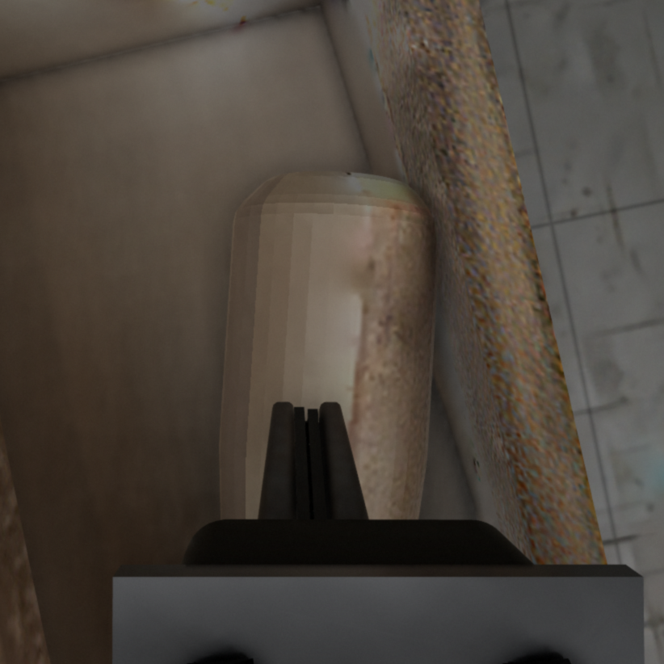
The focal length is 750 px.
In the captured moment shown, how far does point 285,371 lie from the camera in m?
0.185

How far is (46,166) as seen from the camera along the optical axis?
0.768 feet

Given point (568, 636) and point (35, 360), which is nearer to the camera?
point (568, 636)

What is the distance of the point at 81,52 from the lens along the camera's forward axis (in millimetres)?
229

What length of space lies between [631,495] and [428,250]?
0.985m

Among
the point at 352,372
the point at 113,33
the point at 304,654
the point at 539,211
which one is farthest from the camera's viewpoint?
the point at 539,211

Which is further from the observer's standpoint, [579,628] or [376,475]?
[376,475]

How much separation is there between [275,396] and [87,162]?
10.7 cm

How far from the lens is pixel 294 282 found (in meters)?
0.185

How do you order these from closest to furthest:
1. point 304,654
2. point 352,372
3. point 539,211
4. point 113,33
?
point 304,654 → point 352,372 → point 113,33 → point 539,211

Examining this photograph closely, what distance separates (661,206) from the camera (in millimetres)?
1069

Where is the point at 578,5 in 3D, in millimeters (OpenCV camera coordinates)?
(342, -456, 1059)

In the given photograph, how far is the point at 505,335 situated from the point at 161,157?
4.83 inches

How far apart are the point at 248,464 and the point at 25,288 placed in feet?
0.328

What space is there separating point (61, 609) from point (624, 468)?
3.179ft

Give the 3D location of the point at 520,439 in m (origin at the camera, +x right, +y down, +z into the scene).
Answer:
(0.046, 0.026, 0.188)

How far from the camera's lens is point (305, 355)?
18.4 centimetres

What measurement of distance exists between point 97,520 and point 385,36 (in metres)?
0.169

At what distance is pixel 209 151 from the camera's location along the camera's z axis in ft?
0.779

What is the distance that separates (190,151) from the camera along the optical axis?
0.778ft

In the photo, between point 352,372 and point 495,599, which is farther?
point 352,372

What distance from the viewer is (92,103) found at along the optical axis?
0.235 m

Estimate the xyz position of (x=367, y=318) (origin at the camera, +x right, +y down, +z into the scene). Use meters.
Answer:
(0.008, -0.003, 0.185)
